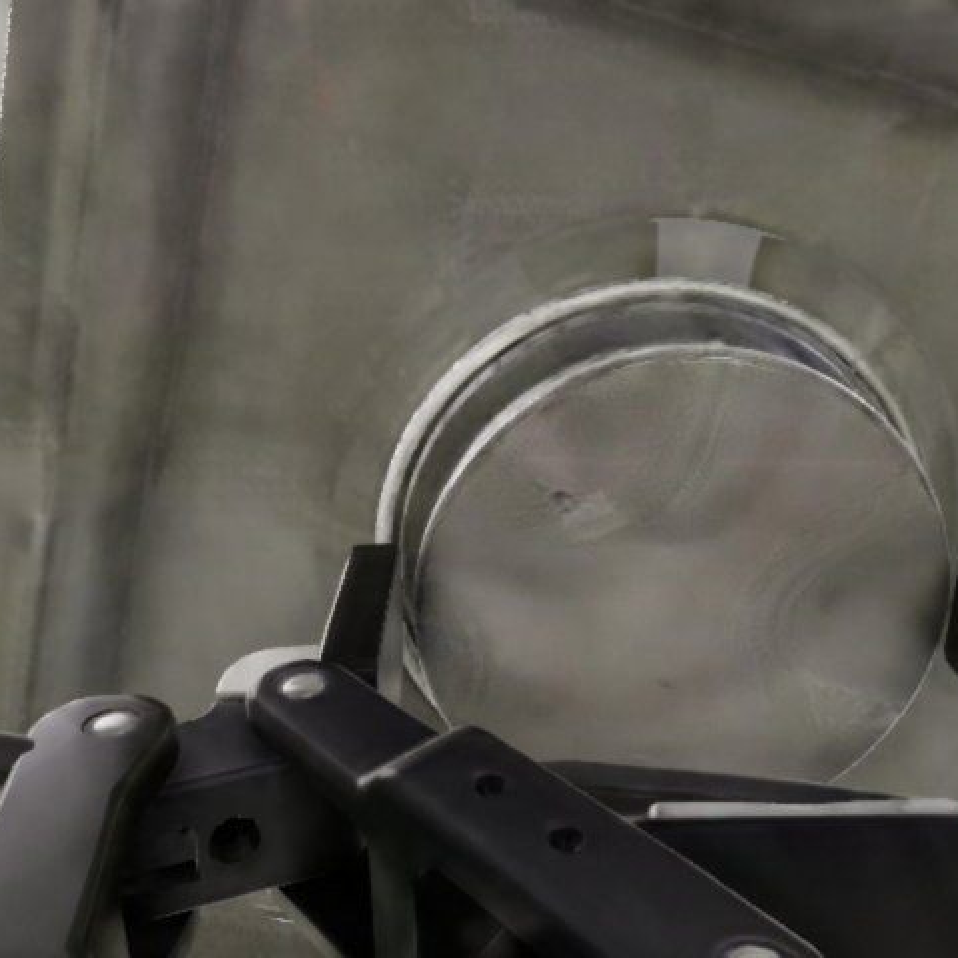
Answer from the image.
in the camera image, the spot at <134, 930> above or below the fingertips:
below
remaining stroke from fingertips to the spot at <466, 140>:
0.6 inches
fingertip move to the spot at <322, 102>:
2.1 inches to the left / 2.8 inches up / 0.6 inches forward
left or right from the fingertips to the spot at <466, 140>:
left
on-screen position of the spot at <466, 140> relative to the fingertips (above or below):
above
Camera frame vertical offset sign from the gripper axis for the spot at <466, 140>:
up
